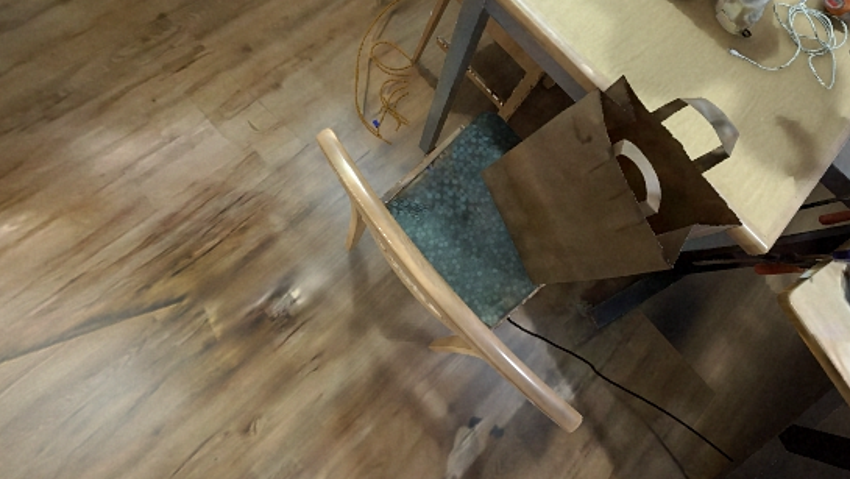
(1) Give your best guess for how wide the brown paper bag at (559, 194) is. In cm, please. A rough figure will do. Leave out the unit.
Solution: 29
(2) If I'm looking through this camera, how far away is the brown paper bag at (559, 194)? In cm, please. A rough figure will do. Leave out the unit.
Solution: 68
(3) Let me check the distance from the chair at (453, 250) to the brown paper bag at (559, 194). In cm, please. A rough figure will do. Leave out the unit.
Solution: 28
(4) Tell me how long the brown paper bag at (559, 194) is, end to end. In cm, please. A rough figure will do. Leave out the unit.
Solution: 44
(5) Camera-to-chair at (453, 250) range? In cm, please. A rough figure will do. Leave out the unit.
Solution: 86
